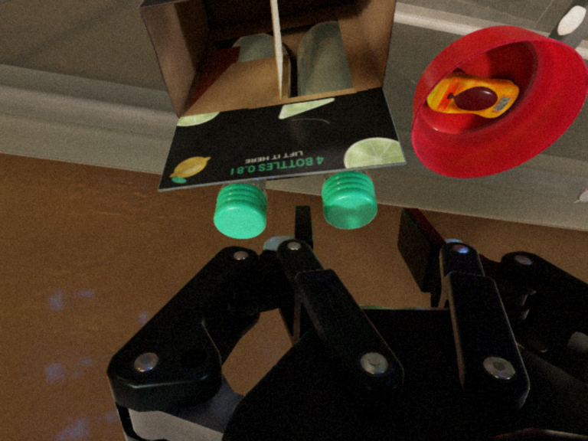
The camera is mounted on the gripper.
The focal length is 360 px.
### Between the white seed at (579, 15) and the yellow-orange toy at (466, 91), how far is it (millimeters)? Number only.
84

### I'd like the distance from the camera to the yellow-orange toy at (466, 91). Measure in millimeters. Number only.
281

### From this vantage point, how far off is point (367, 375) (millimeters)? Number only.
69

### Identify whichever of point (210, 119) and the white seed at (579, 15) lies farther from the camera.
white seed at (579, 15)

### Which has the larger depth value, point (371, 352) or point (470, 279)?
point (470, 279)

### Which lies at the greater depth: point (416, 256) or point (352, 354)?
point (416, 256)

